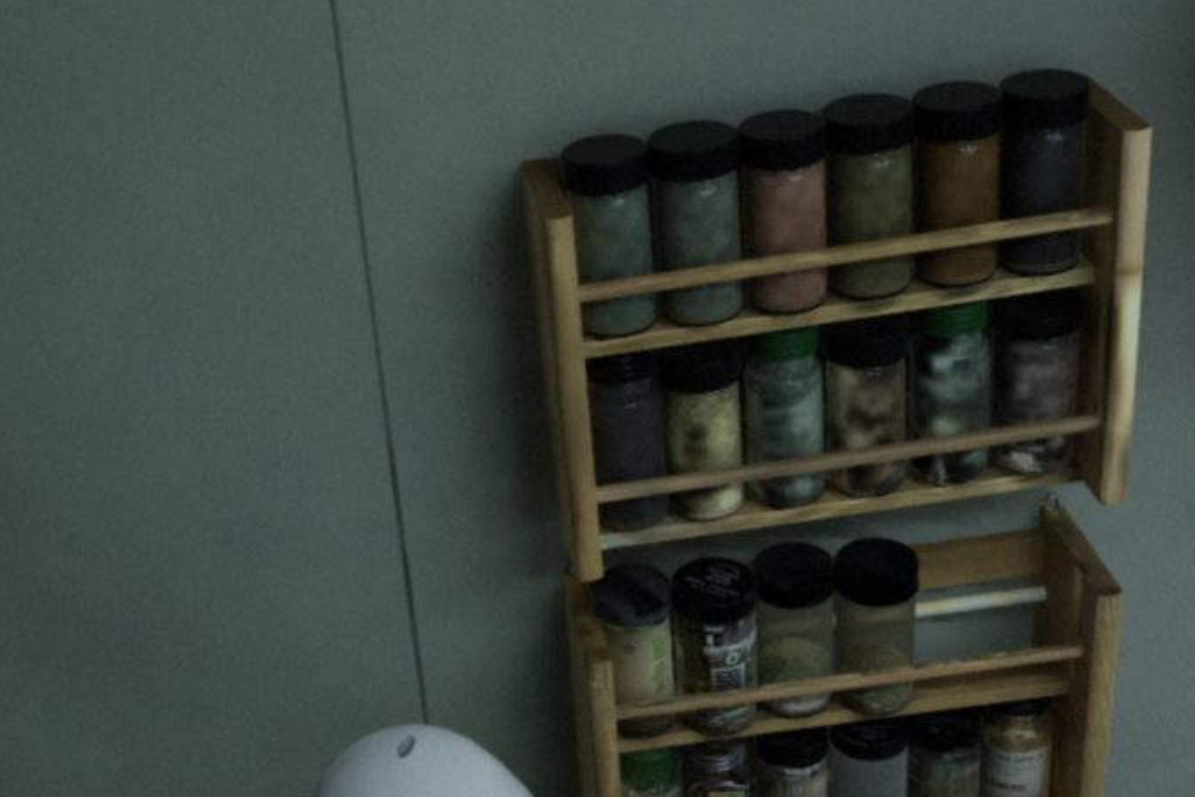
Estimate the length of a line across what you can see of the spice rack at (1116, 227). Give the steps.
True span: about 33.5 cm
Edge pixels: (541, 372), (1141, 284)
Apparent span = sqrt((1141 - 541)^2 + (372 - 284)^2) = 606 px
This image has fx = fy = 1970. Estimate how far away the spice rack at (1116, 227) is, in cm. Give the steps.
Depth = focal length * true span / apparent span = 1970 * 33.5 / 606 = 108.9 cm
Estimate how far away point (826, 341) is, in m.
1.152
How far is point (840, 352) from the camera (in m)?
1.142
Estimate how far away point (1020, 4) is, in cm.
110.7
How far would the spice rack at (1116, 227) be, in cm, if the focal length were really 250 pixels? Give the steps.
Depth = focal length * true span / apparent span = 250 * 33.5 / 606 = 13.8 cm
